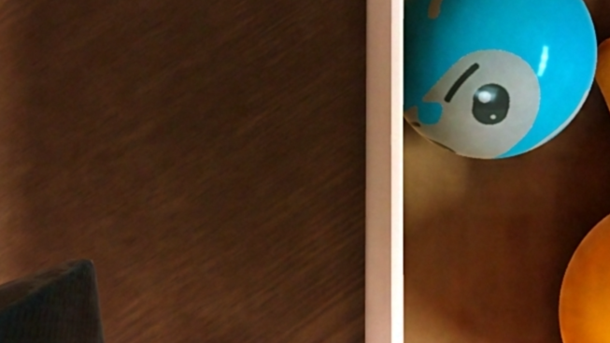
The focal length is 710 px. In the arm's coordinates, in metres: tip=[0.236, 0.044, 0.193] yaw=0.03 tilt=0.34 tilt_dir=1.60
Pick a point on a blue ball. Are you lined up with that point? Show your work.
Blue ball: at (487, 68)
Going straight down, the gripper lands at: (335, 185)
Offset right in the picture ≈ 0.037 m
Offset up in the picture ≈ 0.035 m
Picture right, in the arm's axes = (cos(yaw), sin(yaw)) = (cos(0.03), sin(0.03)) = (1.000, 0.030)
Picture up, in the arm's axes = (-sin(yaw), cos(yaw)) = (-0.030, 1.000)
Move = offset right · picture right + offset up · picture up = 0.037 · (1.000, 0.030) + 0.035 · (-0.030, 1.000) = (0.036, 0.036) m
New position = tip + move = (0.236, 0.044) + (0.036, 0.036) = (0.272, 0.080) m
Distance to move = √(0.036² + 0.036²) = 0.051 m
Lined up (within 0.02 m)? 0.051 ≥ 0.02, so no
